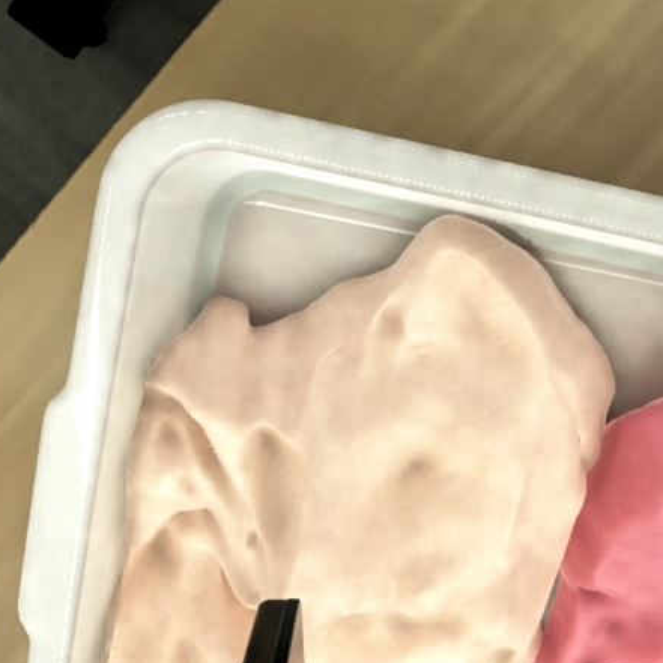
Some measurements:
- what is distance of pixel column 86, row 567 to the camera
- 0.315 m
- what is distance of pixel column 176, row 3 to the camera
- 1.062 m
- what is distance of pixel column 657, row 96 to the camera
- 0.374 m
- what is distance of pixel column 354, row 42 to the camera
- 0.375 m
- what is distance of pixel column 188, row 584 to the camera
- 0.362 m
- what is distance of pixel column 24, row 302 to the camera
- 0.396 m
